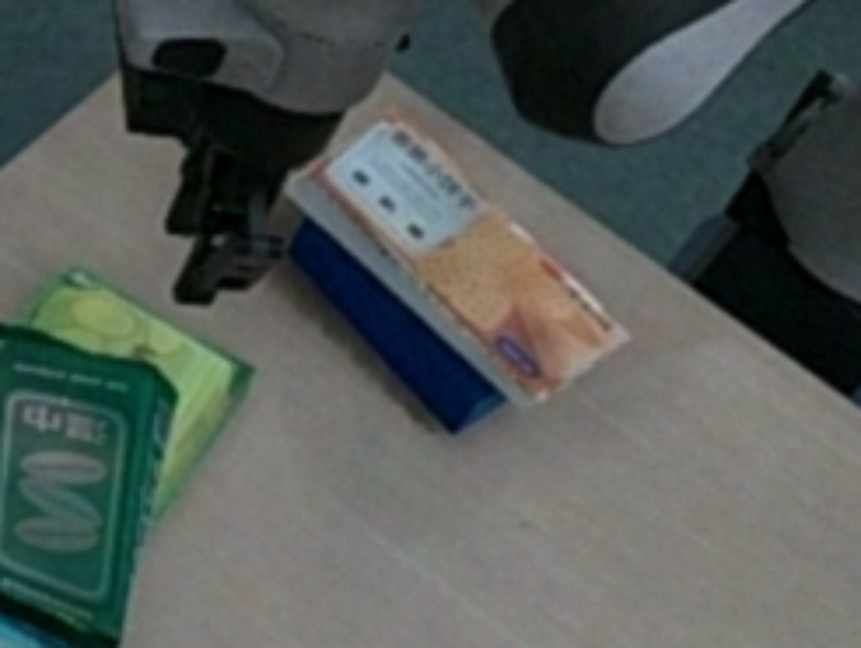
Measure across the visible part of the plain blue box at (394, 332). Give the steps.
Actual size: about 16.1 cm
Endpoints: (297, 234), (478, 416)
Size in the image = sqrt((478 - 297)^2 + (416 - 234)^2) = 257 px
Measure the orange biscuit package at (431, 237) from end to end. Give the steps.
Actual size: about 20.2 cm
Endpoints: (339, 147), (574, 377)
Size in the image = sqrt((574 - 339)^2 + (377 - 147)^2) = 329 px
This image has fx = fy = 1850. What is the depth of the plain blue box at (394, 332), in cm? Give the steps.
Distance = focal length * actual size / size in the image = 1850 * 16.1 / 257 = 115.9 cm
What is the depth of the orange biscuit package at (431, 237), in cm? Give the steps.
Distance = focal length * actual size / size in the image = 1850 * 20.2 / 329 = 113.6 cm
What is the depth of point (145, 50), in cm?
81.4
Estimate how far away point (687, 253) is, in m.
1.87
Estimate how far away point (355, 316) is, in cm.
115.1
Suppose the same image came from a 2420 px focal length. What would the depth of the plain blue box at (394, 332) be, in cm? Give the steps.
Distance = focal length * actual size / size in the image = 2420 * 16.1 / 257 = 151.6 cm
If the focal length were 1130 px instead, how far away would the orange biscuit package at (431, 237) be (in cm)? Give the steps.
Distance = focal length * actual size / size in the image = 1130 * 20.2 / 329 = 69.4 cm
